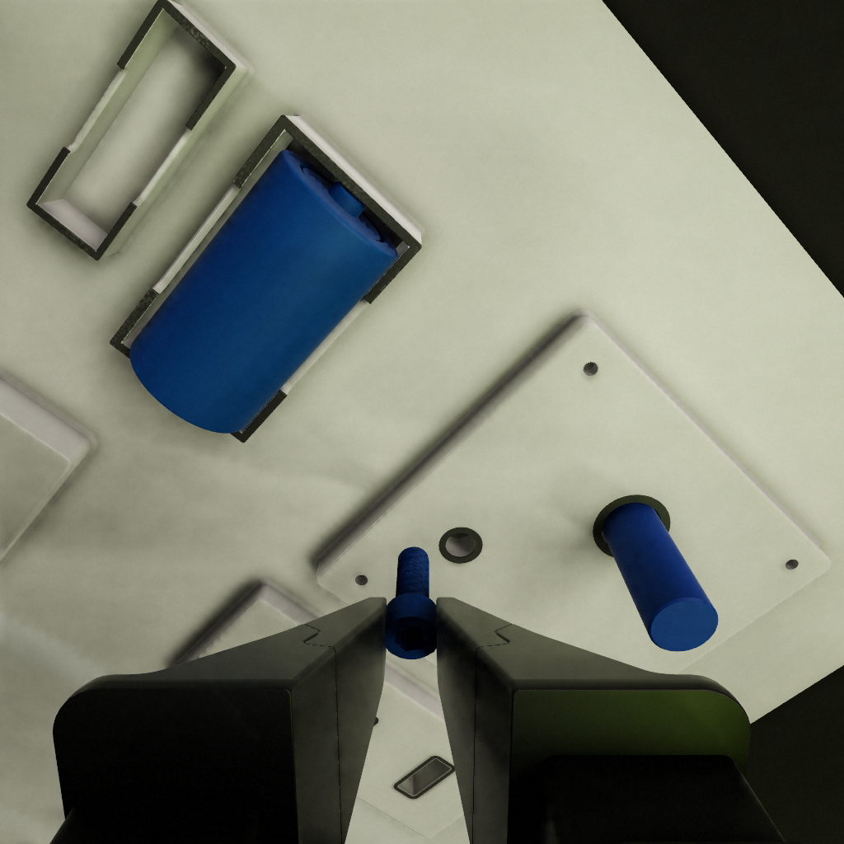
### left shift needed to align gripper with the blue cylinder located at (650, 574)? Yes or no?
No.

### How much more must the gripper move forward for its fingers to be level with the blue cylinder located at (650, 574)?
0.8 centimetres.

